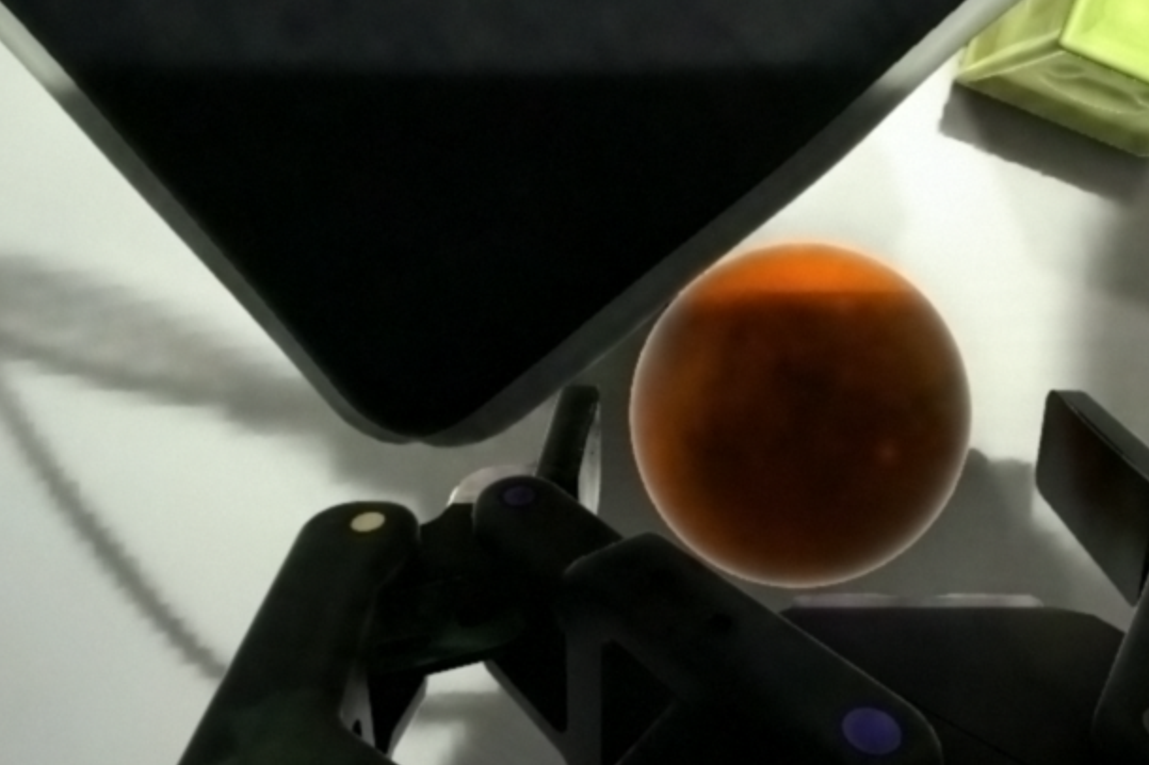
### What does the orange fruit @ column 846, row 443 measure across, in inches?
About 2.6 in, judging by the image.

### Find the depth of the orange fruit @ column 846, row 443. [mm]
Its depth is about 142 mm.

